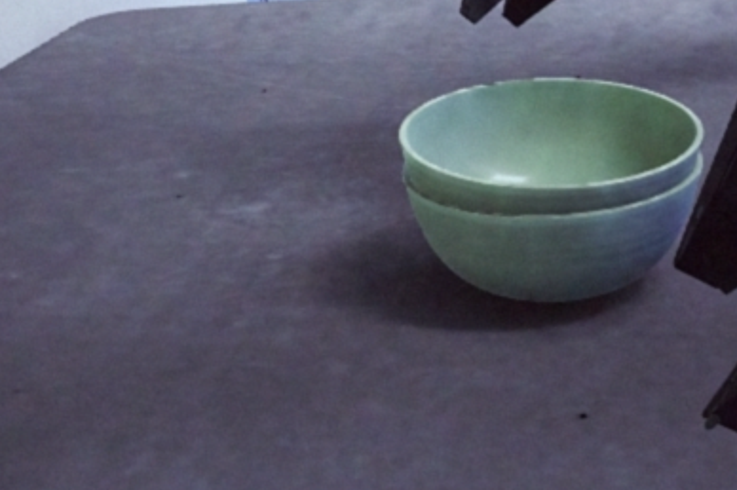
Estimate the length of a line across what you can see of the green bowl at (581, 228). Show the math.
Real size ~ 11.0 cm
Opposite edges: (423, 233), (683, 225)
Size in pixels = sqrt((683 - 423)**2 + (233 - 225)**2) = 260 px
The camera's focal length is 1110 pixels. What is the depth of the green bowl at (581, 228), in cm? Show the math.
Distance = focal length * real size / size in pixels = 1110 * 11.0 / 260 = 47.0 cm
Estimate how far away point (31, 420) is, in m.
0.444
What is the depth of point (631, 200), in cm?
44.5
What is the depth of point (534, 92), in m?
0.551
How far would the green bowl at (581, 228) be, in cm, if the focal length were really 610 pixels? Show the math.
Distance = focal length * real size / size in pixels = 610 * 11.0 / 260 = 25.8 cm
